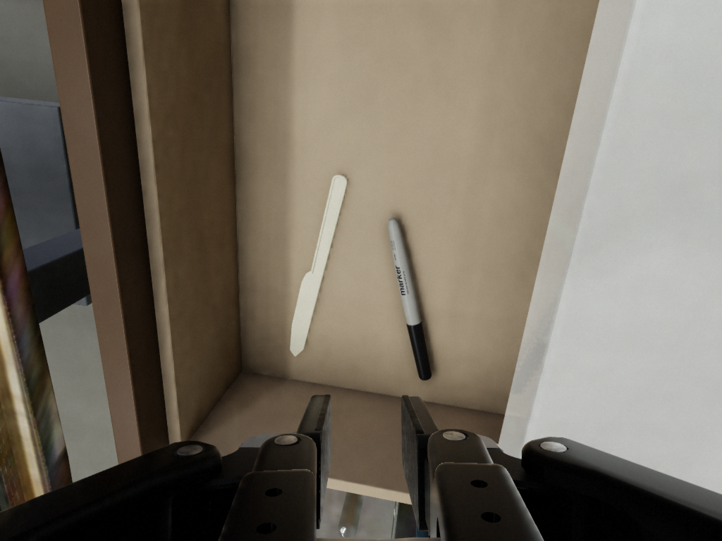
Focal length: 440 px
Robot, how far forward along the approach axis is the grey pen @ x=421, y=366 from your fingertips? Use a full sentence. Measured along the approach axis, the fingertips are short of the grey pen @ x=421, y=366 by 220 millimeters.
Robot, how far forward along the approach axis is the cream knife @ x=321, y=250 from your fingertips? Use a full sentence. Measured along the approach axis, the fingertips are short of the cream knife @ x=321, y=250 by 211 millimeters.
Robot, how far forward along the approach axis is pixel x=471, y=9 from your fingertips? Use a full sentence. Measured along the approach axis, the fingertips are short of pixel x=471, y=9 by 139 millimeters.
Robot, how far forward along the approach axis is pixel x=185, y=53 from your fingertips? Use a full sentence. Measured along the approach axis, the fingertips are short of pixel x=185, y=53 by 119 millimeters.
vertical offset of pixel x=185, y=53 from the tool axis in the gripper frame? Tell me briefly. Go 177 millimeters up.
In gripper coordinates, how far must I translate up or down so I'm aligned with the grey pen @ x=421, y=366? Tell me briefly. Move the gripper 27 millimeters down.
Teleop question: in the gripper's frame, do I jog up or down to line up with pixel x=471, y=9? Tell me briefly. The gripper should go up.
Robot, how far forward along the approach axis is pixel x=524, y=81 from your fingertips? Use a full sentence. Measured along the approach axis, the fingertips are short of pixel x=524, y=81 by 148 millimeters.
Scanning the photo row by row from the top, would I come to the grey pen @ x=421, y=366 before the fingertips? Yep.
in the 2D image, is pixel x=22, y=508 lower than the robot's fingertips Yep.
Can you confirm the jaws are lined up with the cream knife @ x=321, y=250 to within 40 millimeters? nope
